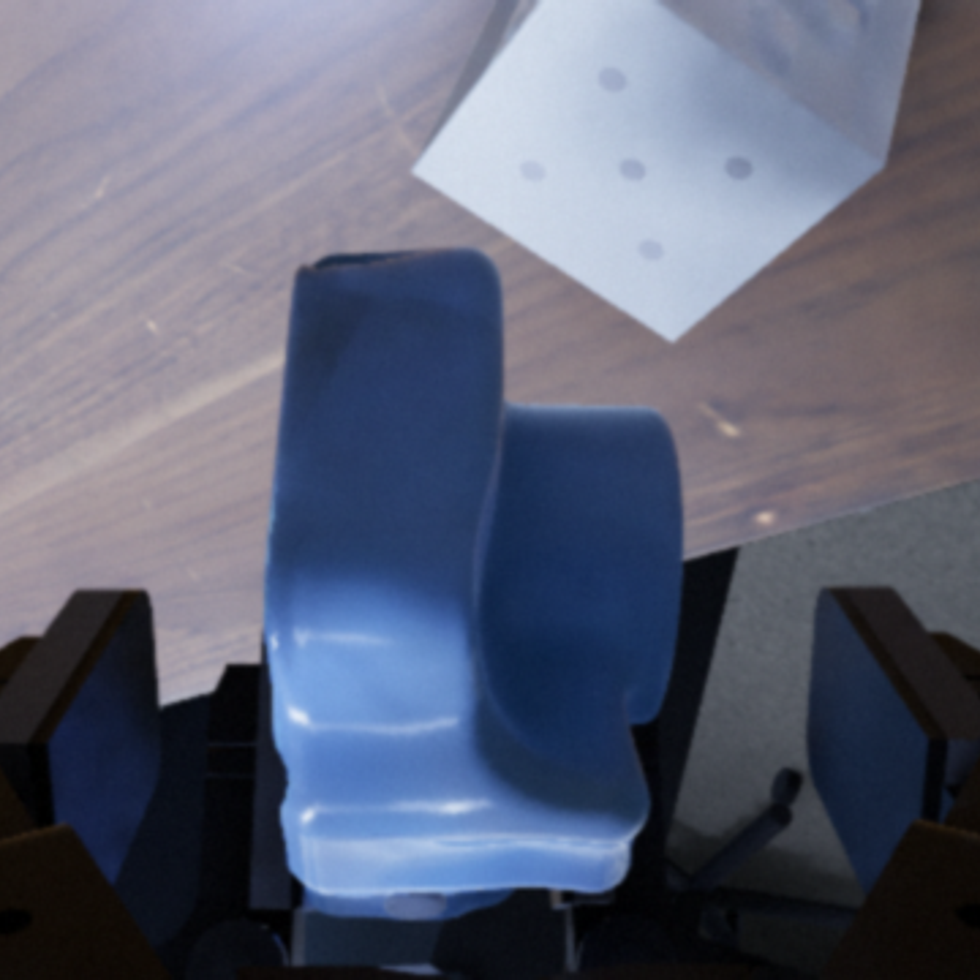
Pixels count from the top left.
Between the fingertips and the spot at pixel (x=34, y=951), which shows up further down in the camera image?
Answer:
the spot at pixel (x=34, y=951)
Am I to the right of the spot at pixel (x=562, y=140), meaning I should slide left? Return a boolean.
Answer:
false
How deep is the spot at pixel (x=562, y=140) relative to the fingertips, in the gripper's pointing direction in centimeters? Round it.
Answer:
9
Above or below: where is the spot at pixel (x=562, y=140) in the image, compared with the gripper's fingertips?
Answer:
above
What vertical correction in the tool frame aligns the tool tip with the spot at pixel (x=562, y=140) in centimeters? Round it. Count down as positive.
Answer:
-5
